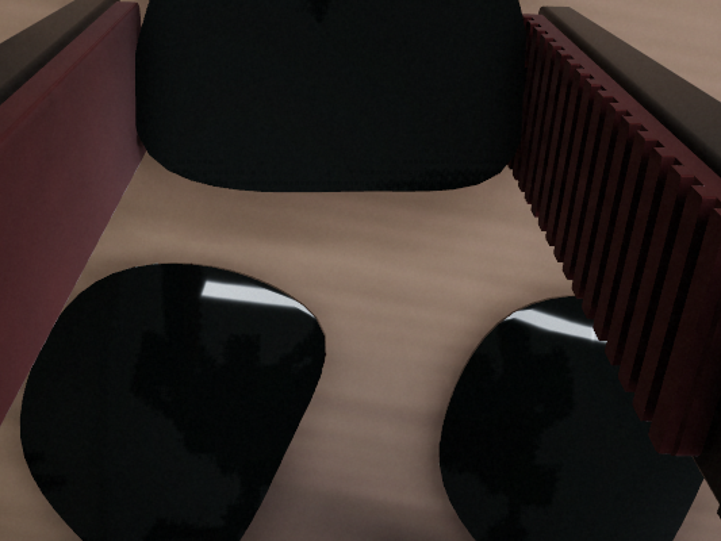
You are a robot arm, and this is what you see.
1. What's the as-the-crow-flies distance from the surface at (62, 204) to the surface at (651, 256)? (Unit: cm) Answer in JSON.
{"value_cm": 5.6}
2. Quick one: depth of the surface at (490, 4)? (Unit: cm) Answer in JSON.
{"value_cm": 11.2}
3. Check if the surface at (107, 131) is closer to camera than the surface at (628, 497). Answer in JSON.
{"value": true}
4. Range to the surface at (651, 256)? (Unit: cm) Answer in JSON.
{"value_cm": 6.9}
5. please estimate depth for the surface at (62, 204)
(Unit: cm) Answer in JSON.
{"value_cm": 8.1}
